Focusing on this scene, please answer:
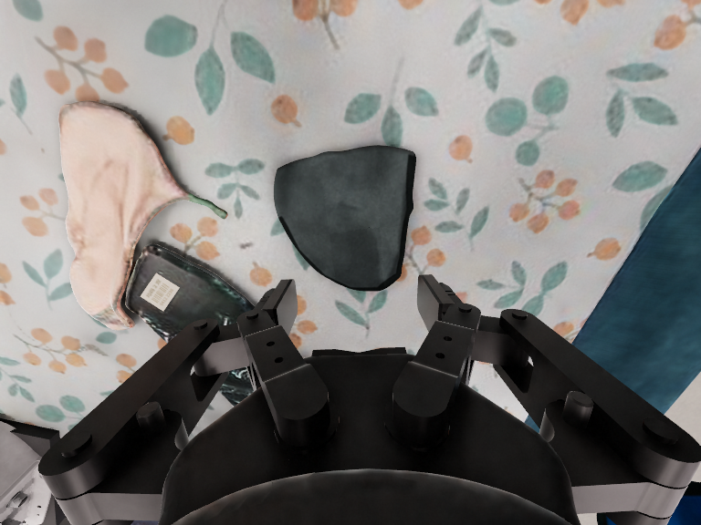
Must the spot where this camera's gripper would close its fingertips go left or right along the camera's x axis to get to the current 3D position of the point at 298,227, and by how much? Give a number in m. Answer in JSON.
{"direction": "left", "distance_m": 0.054}

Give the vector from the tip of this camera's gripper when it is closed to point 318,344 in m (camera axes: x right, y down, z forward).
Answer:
(-0.042, 0.080, 0.163)

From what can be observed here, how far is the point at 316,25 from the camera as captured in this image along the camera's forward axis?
8.46 inches

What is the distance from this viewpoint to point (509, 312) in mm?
105

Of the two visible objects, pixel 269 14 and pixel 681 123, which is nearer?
pixel 269 14

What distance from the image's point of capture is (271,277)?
0.289m

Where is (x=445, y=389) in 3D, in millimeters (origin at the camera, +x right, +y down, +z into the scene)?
(21, 29, 60)

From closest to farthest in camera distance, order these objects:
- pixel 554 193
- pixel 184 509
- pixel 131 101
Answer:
pixel 184 509
pixel 131 101
pixel 554 193

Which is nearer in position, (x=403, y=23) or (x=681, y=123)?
(x=403, y=23)

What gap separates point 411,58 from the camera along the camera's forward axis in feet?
0.730

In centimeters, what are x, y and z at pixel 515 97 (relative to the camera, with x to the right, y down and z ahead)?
(14.2, -14.2, 23.2)

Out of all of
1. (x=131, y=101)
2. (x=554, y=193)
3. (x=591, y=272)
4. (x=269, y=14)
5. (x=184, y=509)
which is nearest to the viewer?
(x=184, y=509)

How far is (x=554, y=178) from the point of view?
10.03 inches

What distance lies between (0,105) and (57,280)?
16.6 centimetres

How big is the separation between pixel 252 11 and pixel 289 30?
3.1cm

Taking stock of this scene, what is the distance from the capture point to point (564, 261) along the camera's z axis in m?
0.283

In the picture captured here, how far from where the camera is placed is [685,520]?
0.253m

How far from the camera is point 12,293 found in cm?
29.5

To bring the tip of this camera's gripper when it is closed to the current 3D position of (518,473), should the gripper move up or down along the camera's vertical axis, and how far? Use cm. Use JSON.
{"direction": "down", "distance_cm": 2.3}

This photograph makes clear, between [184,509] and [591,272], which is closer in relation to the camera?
[184,509]

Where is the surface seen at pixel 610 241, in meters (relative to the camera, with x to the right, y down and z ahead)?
(0.265, -0.022, 0.276)

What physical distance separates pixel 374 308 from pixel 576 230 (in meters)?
0.220

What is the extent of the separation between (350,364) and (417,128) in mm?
226

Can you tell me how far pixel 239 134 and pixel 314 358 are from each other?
231 millimetres

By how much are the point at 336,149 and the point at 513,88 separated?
159 millimetres

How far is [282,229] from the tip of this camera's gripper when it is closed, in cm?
14.6

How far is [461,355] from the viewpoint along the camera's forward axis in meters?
0.075
